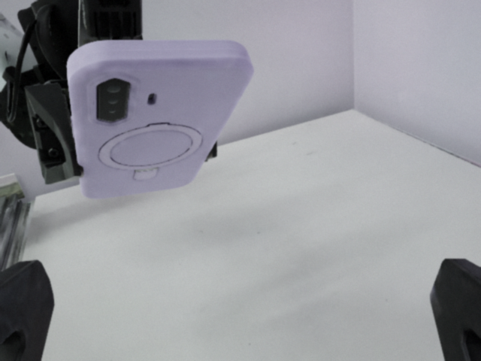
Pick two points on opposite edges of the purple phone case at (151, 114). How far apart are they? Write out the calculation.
Actual span ≈ 7.5 cm
Edges: (71, 122), (235, 107)
Span in pixels = sqrt((235 - 71)^2 + (122 - 107)^2) = 165 px
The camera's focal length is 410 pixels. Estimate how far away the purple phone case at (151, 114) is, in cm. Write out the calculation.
Distance = focal length * actual span / span in pixels = 410 * 7.5 / 165 = 18.6 cm
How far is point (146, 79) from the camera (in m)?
0.16
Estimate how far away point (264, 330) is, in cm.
42.7
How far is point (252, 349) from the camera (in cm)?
40.9
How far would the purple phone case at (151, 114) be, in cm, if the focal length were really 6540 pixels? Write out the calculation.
Distance = focal length * actual span / span in pixels = 6540 * 7.5 / 165 = 297.3 cm
